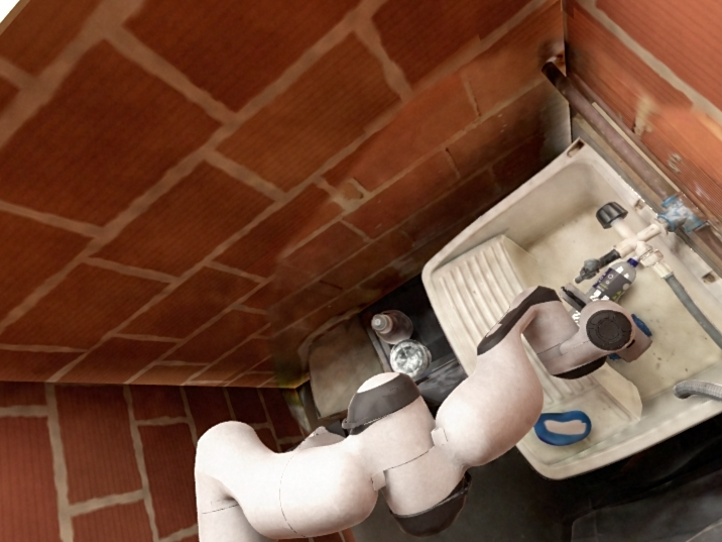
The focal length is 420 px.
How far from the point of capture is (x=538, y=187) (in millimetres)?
927

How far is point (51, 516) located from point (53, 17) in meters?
0.968

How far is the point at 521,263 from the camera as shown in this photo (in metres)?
1.065

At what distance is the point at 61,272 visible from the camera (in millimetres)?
770

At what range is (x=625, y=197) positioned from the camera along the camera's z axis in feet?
2.702

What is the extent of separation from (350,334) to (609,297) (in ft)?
2.775

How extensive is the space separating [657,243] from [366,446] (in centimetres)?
70.1

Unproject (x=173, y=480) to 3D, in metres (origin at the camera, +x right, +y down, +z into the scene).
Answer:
(-0.520, 0.586, 1.222)

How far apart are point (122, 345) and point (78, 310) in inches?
8.63

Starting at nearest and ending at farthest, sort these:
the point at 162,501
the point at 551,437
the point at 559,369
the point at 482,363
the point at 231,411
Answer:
the point at 482,363
the point at 559,369
the point at 551,437
the point at 162,501
the point at 231,411

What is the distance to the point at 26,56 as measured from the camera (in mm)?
467

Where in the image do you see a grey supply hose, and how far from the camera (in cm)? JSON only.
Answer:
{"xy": [699, 317], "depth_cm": 67.8}

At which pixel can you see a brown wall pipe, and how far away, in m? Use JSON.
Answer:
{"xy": [677, 219], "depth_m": 0.697}

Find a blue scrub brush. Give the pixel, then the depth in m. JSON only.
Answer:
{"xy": [563, 434], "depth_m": 0.822}

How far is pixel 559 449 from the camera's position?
33.63 inches

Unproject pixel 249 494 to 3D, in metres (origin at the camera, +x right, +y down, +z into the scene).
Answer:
(-0.158, 0.318, 0.623)

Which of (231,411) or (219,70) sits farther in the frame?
(231,411)

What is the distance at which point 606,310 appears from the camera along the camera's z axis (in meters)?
0.716

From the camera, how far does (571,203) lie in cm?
104.4

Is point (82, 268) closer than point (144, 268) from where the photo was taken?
Yes
